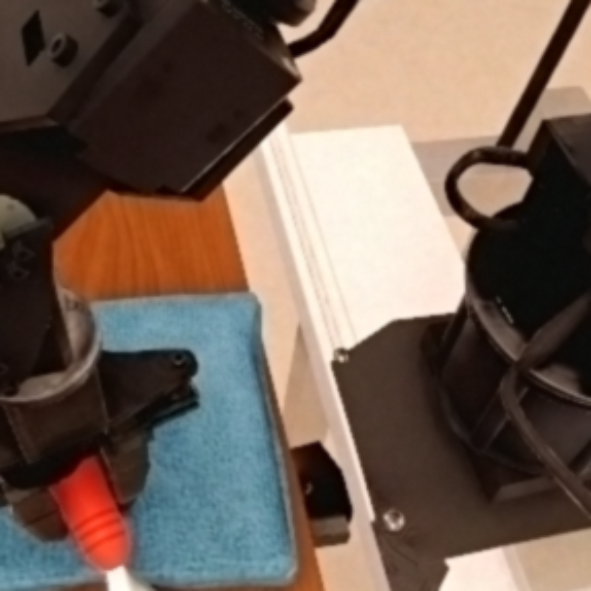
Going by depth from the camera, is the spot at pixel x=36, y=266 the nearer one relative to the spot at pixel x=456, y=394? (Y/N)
Y
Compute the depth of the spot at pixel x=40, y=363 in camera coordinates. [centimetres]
The spot at pixel x=40, y=363 sits about 20.9 centimeters away.
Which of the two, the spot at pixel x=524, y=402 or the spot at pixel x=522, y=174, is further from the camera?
I think the spot at pixel x=522, y=174.
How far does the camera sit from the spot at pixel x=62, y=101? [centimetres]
The spot at pixel x=62, y=101 sits about 12.4 centimeters away.
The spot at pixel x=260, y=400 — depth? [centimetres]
Somewhere near 37.5 centimeters.
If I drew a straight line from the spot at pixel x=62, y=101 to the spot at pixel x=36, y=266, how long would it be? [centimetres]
It's about 5.5 centimeters.
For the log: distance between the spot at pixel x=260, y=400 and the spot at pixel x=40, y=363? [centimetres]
About 17.7 centimeters.
